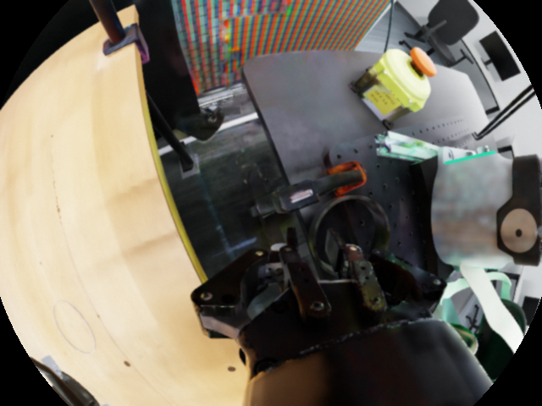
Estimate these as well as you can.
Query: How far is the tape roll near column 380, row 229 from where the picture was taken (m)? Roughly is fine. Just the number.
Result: 0.18
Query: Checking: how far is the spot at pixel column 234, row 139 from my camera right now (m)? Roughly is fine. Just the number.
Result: 1.04
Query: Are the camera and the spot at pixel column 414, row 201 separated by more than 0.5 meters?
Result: No
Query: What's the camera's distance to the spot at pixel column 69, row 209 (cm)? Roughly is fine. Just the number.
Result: 13
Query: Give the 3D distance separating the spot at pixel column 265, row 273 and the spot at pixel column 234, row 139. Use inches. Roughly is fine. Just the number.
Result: 40
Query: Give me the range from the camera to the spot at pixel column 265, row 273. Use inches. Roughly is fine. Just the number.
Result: 5
